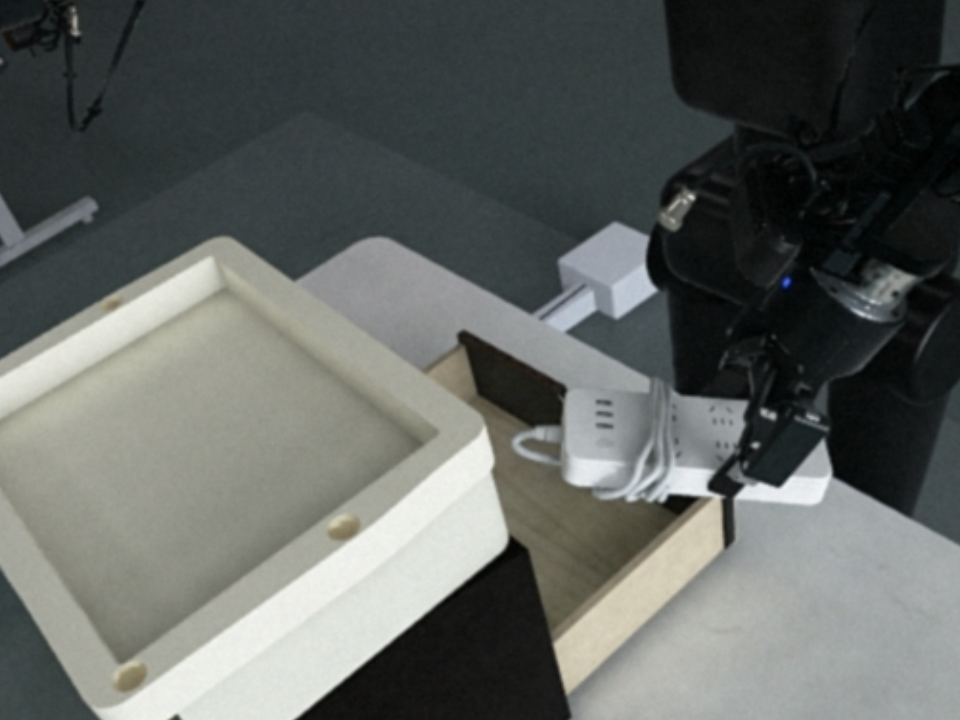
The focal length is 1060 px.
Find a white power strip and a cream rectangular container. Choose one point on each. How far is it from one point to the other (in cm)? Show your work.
White power strip: at (696, 439), depth ≈ 74.9 cm
Cream rectangular container: at (265, 464), depth ≈ 67.4 cm
Offset across the image ≈ 29.4 cm
Depth offset = 74.9 − 67.4 = 7.5 cm
Straight-line distance = √(offset across the image² + depth offset²) = √(29.4² + 7.5²) = 30.3 cm
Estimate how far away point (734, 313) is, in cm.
119.1
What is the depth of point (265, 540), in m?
0.628
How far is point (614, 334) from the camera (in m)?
2.274
